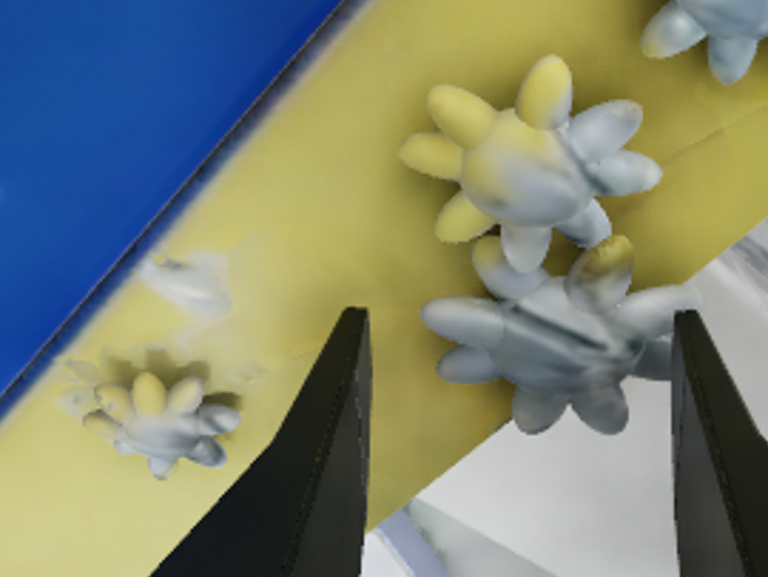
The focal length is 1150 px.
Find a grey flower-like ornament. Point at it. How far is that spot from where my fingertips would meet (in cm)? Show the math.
Where the fingertips would meet: pixel (523, 387), depth ≈ 16.1 cm
Grey flower-like ornament: pixel (172, 427), depth ≈ 17.3 cm
Forward = object depth - fingertip depth = 17.3 - 16.1 = 1.2 cm
Right of the fingertips ≈ -5.3 cm
Down from the fingertips ≈ 0.7 cm
Total distance = √(forward² + right² + down²) = √(1.2² + (-5.3)² + 0.7²) = 5.5 cm
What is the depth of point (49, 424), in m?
0.18
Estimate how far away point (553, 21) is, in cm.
13.4
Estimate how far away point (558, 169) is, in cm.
13.8
